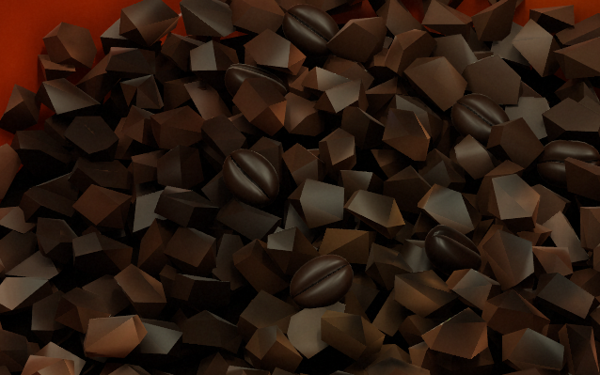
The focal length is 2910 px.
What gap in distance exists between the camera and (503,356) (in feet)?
1.368

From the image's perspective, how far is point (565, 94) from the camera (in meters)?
0.461

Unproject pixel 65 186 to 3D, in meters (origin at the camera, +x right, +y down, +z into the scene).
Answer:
(-0.036, 0.000, 0.450)

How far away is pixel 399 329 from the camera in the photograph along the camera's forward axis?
0.422 m

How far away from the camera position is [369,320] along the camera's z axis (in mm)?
433

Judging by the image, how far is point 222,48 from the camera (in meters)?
0.459

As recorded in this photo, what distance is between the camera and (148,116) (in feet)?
1.481

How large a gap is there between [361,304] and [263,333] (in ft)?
0.064

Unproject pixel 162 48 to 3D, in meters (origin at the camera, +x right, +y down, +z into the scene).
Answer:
(-0.022, -0.022, 0.461)

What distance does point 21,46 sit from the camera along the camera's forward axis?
461 mm

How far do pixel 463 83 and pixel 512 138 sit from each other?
16 millimetres

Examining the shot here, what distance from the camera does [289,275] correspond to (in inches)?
17.25
